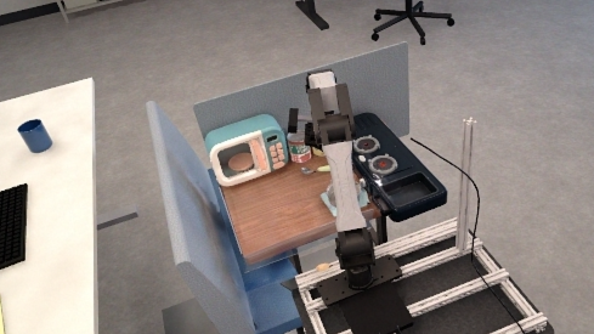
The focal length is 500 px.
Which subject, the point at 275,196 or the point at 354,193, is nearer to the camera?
the point at 354,193

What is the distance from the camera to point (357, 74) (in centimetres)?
159.3

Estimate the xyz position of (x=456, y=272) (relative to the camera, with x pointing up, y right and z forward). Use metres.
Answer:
(-0.259, 0.391, 1.218)

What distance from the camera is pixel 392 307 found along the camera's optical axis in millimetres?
1114

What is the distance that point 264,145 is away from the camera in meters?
1.504

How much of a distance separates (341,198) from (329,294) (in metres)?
0.234

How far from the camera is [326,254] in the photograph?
218.3 centimetres

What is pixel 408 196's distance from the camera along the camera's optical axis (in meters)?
1.375

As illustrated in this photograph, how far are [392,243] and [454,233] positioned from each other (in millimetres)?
163

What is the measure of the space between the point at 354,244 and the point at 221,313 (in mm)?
407

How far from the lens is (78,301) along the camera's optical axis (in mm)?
1255

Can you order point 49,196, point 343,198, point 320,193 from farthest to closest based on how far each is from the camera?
1. point 49,196
2. point 320,193
3. point 343,198

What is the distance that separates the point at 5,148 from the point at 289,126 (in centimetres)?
114.4

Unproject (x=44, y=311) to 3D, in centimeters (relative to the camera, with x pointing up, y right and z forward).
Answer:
(-34.7, -60.6, 124.9)

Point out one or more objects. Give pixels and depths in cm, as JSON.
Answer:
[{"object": "black keyboard", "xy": [5, 232], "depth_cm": 147.1}, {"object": "blue mug", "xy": [37, 129], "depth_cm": 176.1}, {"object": "toy stove", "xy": [408, 193], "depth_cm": 138.3}]

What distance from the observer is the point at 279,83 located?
59.88 inches

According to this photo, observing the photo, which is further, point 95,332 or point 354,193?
point 95,332

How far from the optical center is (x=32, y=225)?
1.508 m
